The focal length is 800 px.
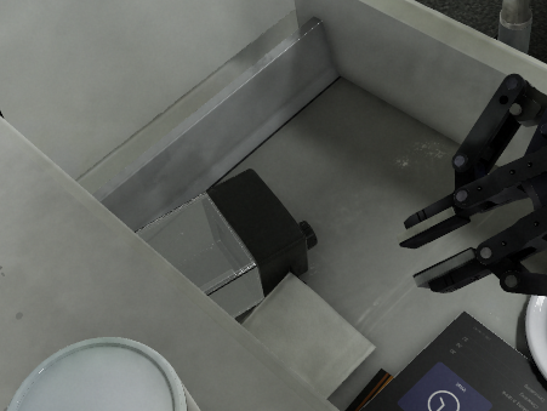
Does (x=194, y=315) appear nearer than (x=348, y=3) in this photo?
Yes

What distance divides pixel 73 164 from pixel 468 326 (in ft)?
3.603

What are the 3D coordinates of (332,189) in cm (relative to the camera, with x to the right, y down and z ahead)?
(5.8, -1.5, 78.5)

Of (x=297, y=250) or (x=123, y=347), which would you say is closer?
(x=123, y=347)

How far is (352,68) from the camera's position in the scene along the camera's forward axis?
0.850m

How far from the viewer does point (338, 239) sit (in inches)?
29.52

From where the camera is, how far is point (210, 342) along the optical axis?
48.2 centimetres

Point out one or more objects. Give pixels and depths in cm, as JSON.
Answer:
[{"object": "leaflet", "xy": [377, 381], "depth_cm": 65.6}]

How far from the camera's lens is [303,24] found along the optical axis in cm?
83.2

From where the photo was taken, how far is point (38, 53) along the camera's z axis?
1.396 m

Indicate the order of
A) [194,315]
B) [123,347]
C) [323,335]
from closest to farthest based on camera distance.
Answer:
1. [123,347]
2. [194,315]
3. [323,335]

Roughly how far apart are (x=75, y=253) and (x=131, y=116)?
1.140m

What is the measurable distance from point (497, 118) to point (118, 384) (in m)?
0.231

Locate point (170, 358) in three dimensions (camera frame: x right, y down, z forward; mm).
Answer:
(-61, 91, 480)

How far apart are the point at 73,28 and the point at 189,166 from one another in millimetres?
743

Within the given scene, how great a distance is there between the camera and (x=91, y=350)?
1.234 ft

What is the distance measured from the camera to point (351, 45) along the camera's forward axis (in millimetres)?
822

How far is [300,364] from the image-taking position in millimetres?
659
